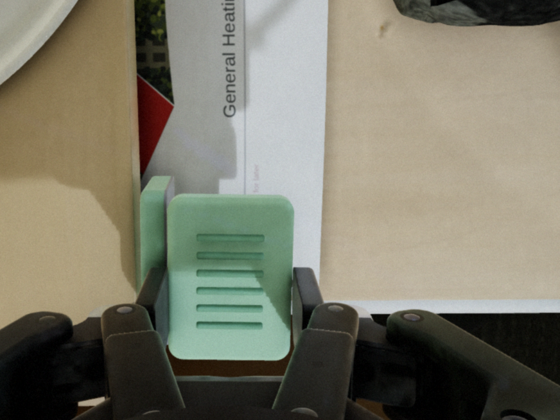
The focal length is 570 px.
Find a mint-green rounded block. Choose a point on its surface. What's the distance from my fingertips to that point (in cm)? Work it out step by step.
Where the fingertips would meet: pixel (229, 294), depth ≈ 19.6 cm
Mint-green rounded block: pixel (216, 236), depth ≈ 18.2 cm
Forward = object depth - fingertip depth = 18.2 - 19.6 = -1.4 cm
Right of the fingertips ≈ -0.4 cm
Down from the fingertips ≈ -2.1 cm
Distance = √(forward² + right² + down²) = √((-1.4)² + (-0.4)² + (-2.1)²) = 2.6 cm
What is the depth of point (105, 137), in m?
0.215
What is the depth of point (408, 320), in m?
0.140
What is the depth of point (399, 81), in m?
0.244
